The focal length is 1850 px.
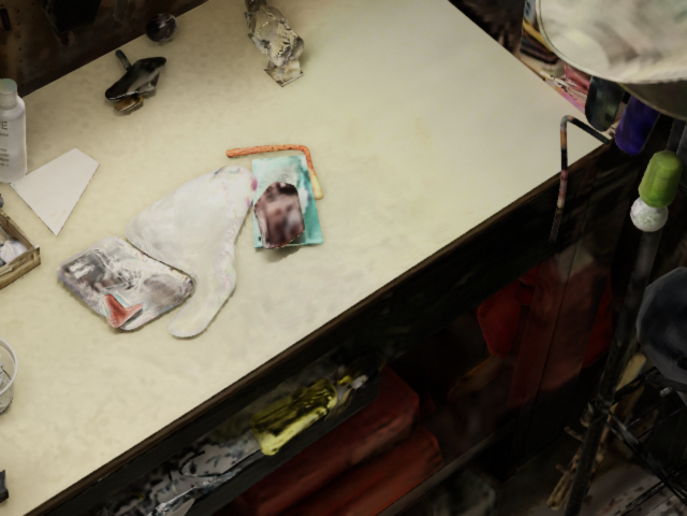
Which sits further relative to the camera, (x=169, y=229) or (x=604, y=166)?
(x=604, y=166)

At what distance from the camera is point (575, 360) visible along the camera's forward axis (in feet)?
10.942

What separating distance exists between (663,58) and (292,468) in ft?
3.632

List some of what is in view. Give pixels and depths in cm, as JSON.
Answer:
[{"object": "small black hardware", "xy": [130, 90], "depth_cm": 273.6}]

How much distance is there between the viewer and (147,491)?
2.512 metres

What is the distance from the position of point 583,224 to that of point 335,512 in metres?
0.620

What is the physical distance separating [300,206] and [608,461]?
3.881 ft

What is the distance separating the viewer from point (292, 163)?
2.695m

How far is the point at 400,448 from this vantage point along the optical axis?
3117mm

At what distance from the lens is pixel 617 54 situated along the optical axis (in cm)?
216.0

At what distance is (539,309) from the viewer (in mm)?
3082

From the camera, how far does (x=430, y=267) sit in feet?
8.696

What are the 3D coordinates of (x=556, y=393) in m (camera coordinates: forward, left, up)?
(3.380, -0.389, -0.248)

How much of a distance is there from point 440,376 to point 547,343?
10.38 inches

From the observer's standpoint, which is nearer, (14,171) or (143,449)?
(143,449)

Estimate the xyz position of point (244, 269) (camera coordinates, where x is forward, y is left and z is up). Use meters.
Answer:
(2.580, 0.138, -0.016)

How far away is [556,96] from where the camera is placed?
2.828 metres

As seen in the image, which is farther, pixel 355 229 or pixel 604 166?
pixel 604 166
